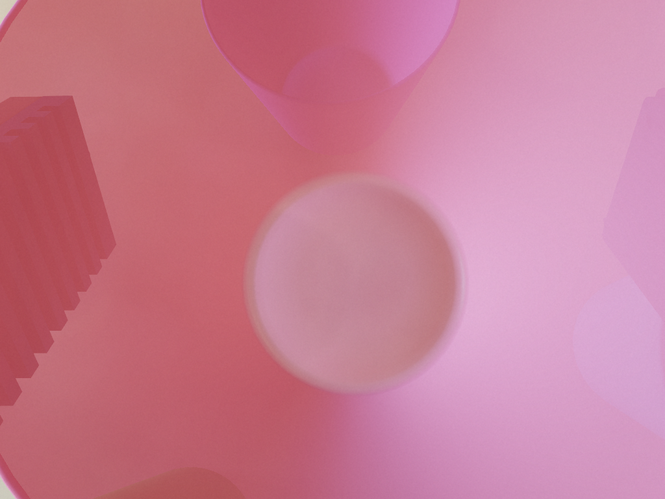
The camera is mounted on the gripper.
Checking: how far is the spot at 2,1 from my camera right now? 24.7 cm
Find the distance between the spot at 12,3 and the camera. 24.7 cm
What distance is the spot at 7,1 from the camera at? 24.7 cm
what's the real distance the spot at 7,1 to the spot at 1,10 0.5 cm
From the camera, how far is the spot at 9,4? 24.7 cm
